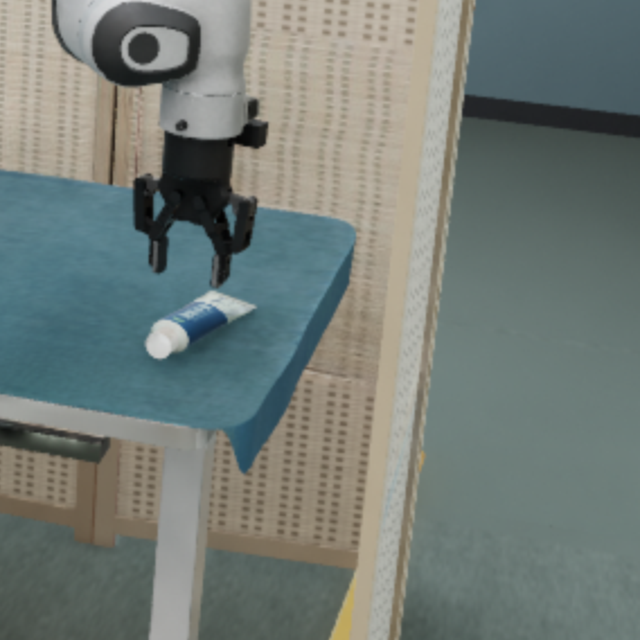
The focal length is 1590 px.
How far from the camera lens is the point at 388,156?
244.3cm

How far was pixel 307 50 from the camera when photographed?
2.398 metres

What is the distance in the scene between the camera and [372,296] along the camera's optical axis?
8.313 feet

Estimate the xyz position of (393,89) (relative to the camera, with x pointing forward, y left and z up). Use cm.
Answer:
(240.4, -11.1, 34.8)

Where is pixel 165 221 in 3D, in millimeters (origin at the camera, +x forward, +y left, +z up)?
(1692, 164, 104)

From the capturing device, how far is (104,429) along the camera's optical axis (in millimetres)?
1553

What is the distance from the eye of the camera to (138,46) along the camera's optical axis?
1542mm

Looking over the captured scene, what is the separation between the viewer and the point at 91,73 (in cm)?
244.6

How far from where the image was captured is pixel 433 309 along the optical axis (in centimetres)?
195.7

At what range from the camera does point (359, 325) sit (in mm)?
2555

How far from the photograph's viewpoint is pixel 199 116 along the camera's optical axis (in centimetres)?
161.2

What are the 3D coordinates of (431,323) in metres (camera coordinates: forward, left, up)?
(1.963, -0.134, -0.003)
